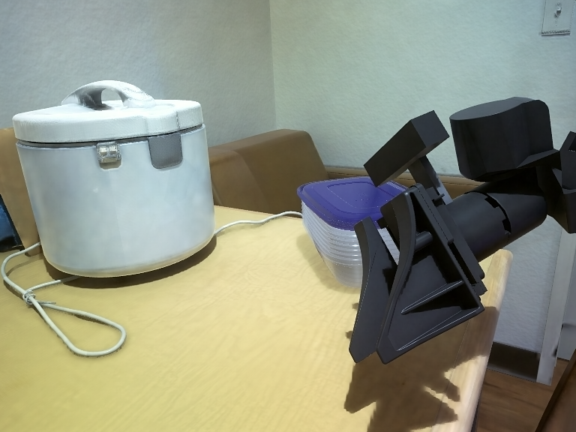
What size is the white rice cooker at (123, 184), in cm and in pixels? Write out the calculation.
Actual size ≈ 28.6 cm
Endpoints: (97, 81), (145, 272)
Size in pixels = √((145 − 97)² + (272 − 81)²) = 197 px
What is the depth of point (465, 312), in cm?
31.4
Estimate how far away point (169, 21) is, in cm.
121.0
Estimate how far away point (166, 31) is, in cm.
120.6
